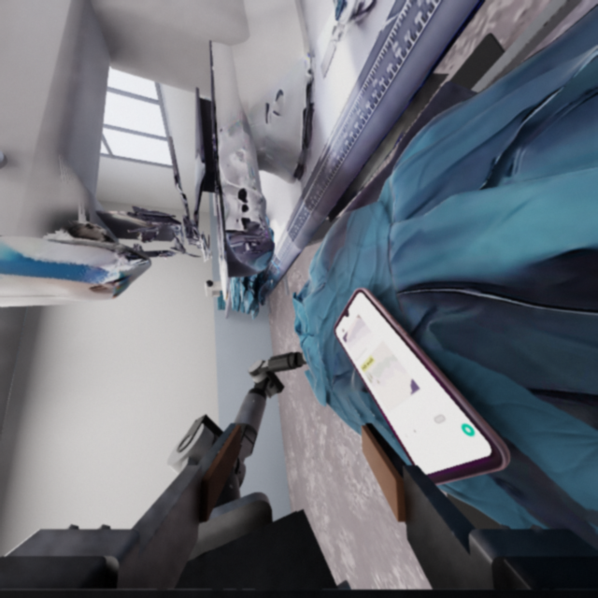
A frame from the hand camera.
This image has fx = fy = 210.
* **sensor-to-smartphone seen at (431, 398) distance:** 15.5 cm.
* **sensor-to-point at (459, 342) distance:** 15.1 cm.
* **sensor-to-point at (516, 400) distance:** 13.6 cm.
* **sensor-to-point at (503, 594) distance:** 3.6 cm.
